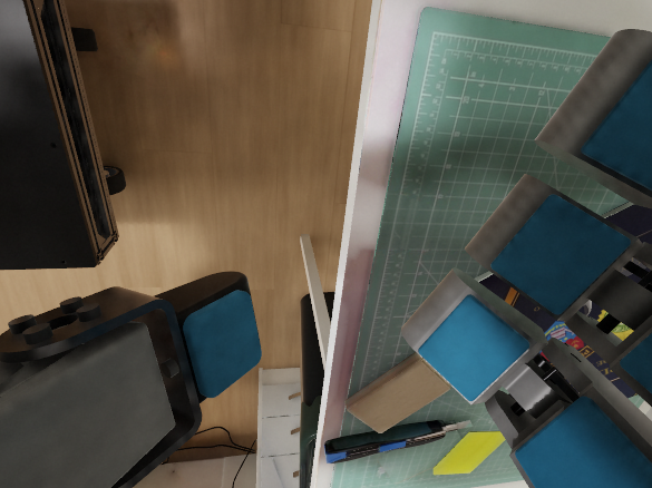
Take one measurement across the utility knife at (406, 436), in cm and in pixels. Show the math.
Actual size ≈ 19.2 cm
Endpoints: (324, 453), (471, 423)
Apparent size = √((471 − 324)² + (453 − 423)²) = 150 px
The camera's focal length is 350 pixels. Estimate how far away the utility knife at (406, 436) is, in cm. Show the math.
Distance from the camera = focal length × actual size ÷ apparent size = 350 × 19.2 ÷ 150 = 44.8 cm
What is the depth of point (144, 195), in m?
1.059
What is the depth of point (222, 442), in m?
1.659
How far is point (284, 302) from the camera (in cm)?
133.6
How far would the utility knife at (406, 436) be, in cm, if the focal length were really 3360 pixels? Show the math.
Distance from the camera = focal length × actual size ÷ apparent size = 3360 × 19.2 ÷ 150 = 430.1 cm
